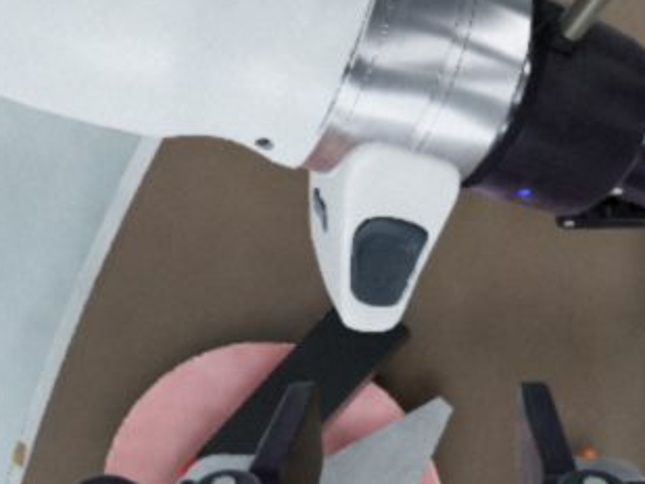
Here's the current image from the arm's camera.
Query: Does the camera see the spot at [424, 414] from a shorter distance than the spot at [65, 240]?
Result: Yep
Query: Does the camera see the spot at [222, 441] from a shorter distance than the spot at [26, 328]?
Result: Yep
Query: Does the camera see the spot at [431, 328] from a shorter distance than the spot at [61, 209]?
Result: Yep
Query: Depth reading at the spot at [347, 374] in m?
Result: The photo places the spot at [347, 374] at a depth of 0.315 meters.
